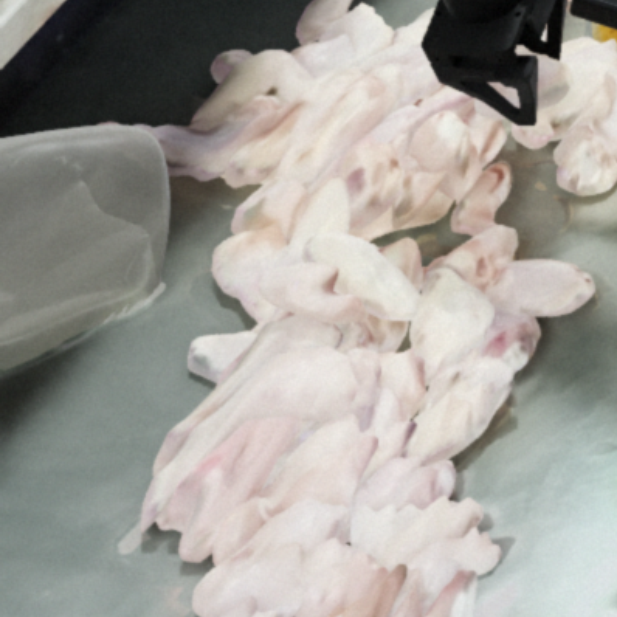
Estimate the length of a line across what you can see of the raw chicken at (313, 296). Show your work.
Physical size ≈ 3.6 cm
Endpoints: (308, 317), (323, 263)
Size in the image = sqrt((323 - 308)^2 + (317 - 263)^2) = 56 px
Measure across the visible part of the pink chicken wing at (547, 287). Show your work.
Physical size ≈ 7.1 cm
Endpoints: (489, 287), (594, 287)
Size in the image = 594 - 489 = 105 px
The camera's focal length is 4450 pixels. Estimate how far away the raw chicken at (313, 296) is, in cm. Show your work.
Distance = focal length * physical size / size in the image = 4450 * 3.6 / 56 = 286.1 cm
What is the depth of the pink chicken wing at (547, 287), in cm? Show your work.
Distance = focal length * physical size / size in the image = 4450 * 7.1 / 105 = 300.9 cm
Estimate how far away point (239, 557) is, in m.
2.705
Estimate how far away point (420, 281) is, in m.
2.875
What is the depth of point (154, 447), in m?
2.863
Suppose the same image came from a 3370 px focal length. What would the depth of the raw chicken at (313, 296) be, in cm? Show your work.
Distance = focal length * physical size / size in the image = 3370 * 3.6 / 56 = 216.6 cm
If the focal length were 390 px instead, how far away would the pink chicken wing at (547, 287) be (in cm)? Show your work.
Distance = focal length * physical size / size in the image = 390 * 7.1 / 105 = 26.4 cm
